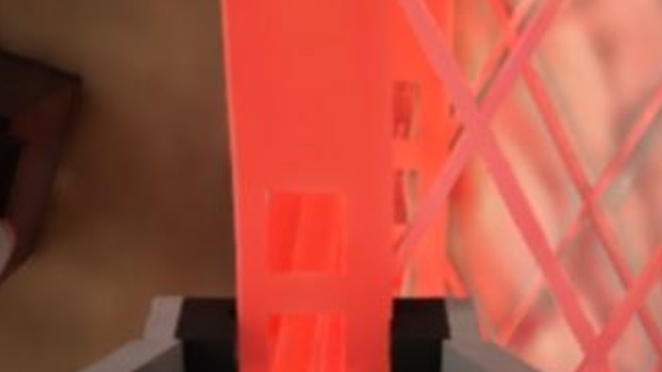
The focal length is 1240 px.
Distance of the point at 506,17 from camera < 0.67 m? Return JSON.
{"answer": true}
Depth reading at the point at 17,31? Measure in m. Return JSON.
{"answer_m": 0.888}
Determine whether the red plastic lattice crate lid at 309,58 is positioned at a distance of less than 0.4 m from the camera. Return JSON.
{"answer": true}
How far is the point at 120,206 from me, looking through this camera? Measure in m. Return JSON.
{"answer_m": 0.913}
